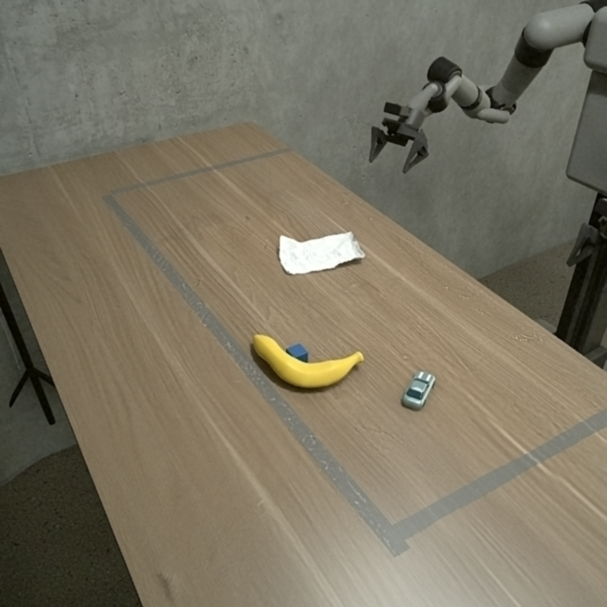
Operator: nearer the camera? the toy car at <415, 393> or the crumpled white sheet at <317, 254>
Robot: the toy car
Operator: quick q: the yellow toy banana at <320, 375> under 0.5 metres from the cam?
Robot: no
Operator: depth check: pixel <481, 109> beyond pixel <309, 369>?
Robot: yes
